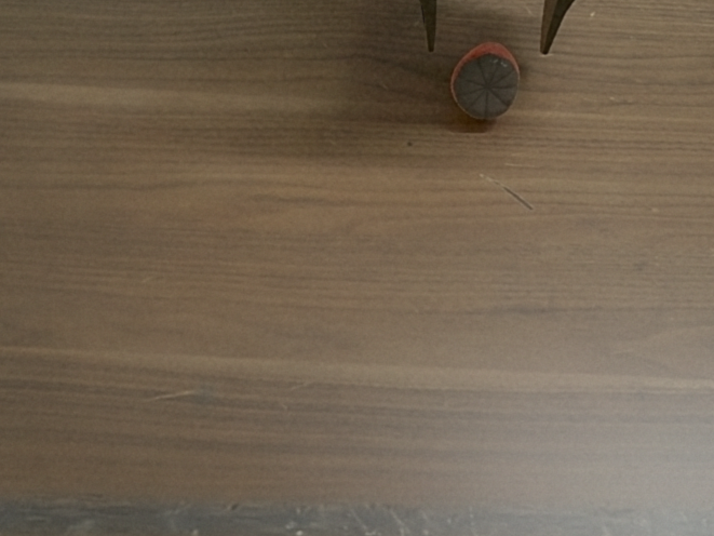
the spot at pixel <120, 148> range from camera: 72.6 cm
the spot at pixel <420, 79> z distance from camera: 75.2 cm
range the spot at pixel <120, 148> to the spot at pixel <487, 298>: 23.3 cm
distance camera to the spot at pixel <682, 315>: 67.3 cm
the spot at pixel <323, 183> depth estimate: 71.5 cm
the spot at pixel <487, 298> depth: 67.8 cm
